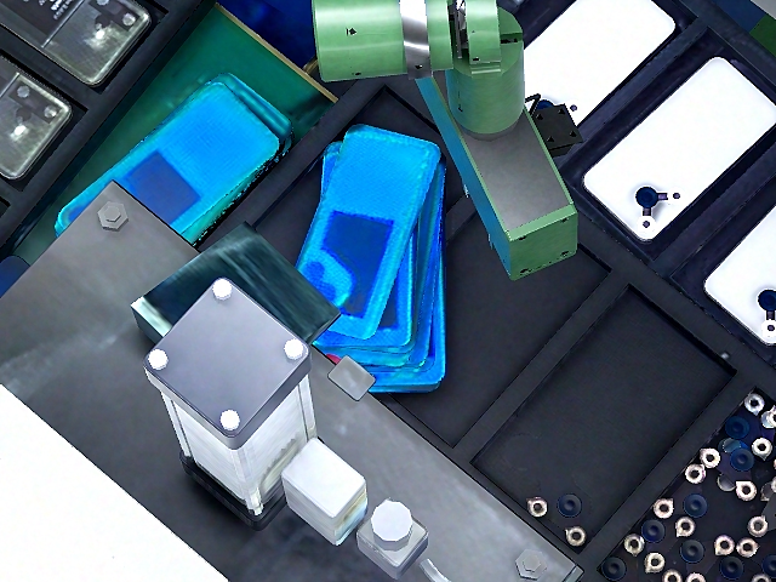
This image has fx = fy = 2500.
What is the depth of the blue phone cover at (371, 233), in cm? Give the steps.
Real size ≈ 7.3 cm
Edges: (315, 213), (407, 246)
Size in the image = √((407 − 315)² + (246 − 213)²) = 98 px
Distance from the camera = focal length × real size ÷ size in the image = 2500 × 7.3 ÷ 98 = 186.2 cm
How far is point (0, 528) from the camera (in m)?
1.336
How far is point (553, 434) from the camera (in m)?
1.774
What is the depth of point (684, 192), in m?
1.915
